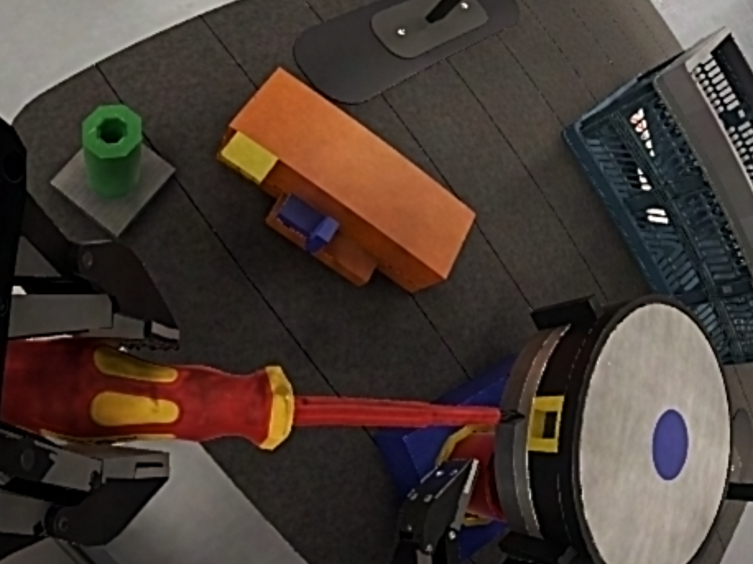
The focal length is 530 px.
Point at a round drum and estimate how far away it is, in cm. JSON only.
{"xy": [551, 540], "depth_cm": 21.7}
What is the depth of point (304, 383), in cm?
31.5
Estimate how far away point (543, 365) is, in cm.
23.4
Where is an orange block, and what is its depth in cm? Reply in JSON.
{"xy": [281, 132], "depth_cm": 28.2}
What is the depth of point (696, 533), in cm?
23.6
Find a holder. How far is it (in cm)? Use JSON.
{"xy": [127, 166], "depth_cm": 23.8}
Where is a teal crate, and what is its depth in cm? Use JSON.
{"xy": [711, 286], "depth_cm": 42.3}
